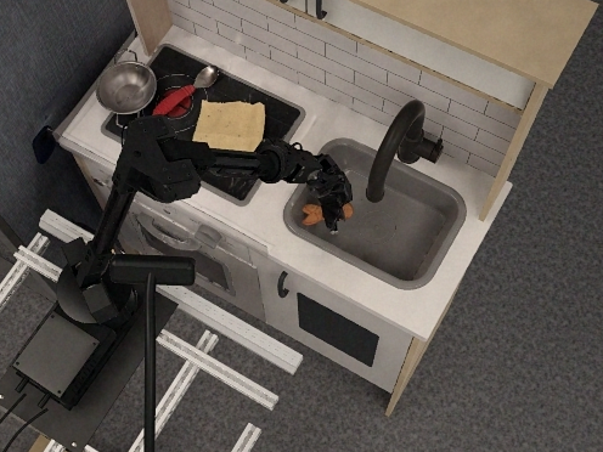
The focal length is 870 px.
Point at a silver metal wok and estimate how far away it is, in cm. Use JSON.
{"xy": [117, 82], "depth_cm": 143.3}
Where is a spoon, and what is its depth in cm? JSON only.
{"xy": [202, 82], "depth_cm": 142.4}
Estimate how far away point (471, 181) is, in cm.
132.3
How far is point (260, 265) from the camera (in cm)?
140.9
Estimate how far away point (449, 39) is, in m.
0.92
